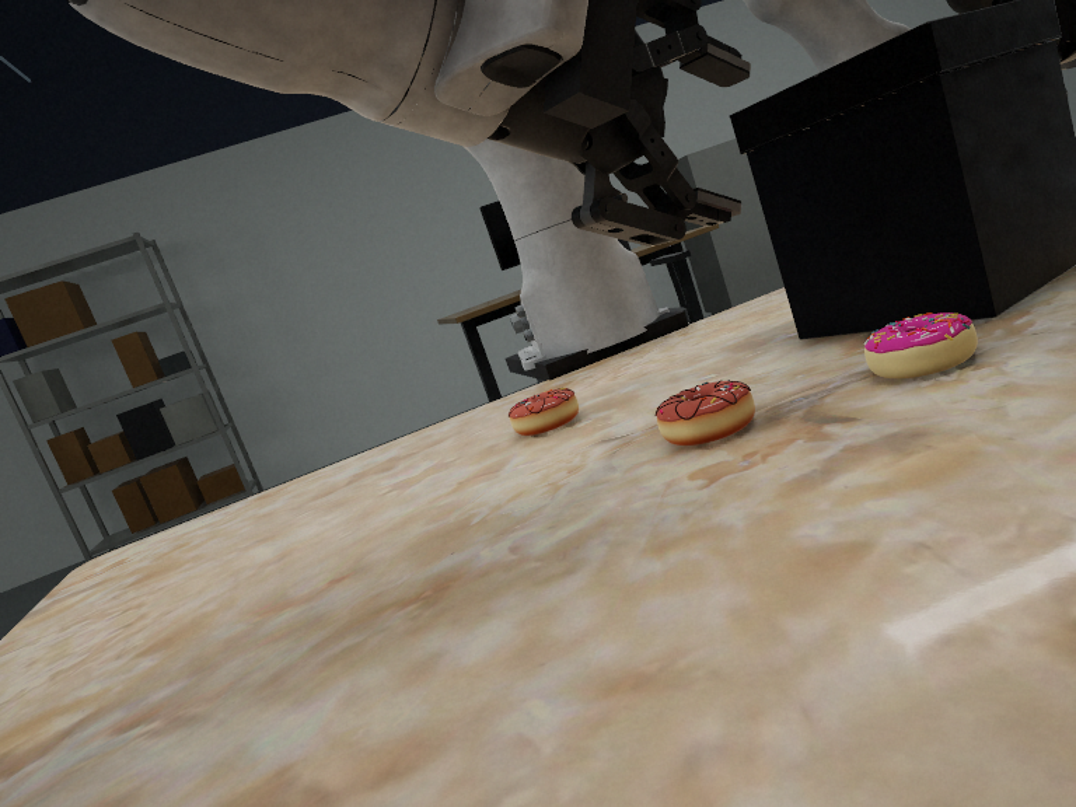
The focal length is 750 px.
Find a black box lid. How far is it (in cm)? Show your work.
Position in the image: (939, 39)
Endpoints: (884, 42), (902, 90)
Apparent span = sqrt((902 - 884)^2 + (90 - 42)^2) = 51 px
Real span ≈ 2.9 cm
Depth = focal length * real span / apparent span = 750 * 2.9 / 51 = 42.6 cm
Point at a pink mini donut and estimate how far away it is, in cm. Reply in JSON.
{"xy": [947, 338], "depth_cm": 38.5}
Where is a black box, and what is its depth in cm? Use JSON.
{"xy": [862, 224], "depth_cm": 49.8}
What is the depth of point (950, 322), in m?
0.391
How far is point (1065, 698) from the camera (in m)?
0.161
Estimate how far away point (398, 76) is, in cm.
30.6
